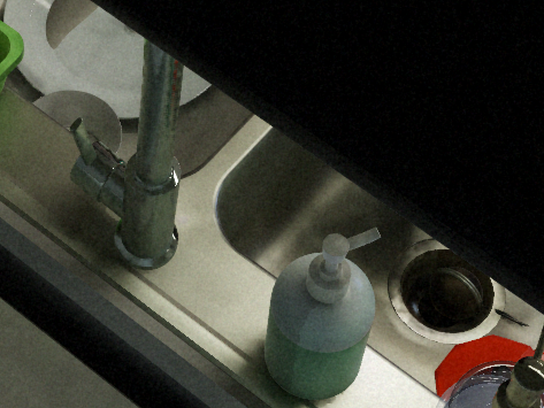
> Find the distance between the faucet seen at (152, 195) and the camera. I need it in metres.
Depth: 1.28 m.
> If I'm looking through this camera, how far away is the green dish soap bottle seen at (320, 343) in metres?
The green dish soap bottle seen at (320, 343) sits about 1.22 m away.
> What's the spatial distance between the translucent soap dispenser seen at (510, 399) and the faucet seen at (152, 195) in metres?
That's roughly 0.32 m.
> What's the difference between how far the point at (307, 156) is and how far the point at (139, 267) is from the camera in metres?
Around 0.24 m deeper.
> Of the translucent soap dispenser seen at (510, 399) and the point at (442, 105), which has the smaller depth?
I'd say the point at (442, 105).
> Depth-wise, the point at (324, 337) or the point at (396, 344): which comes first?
Should be the point at (324, 337).
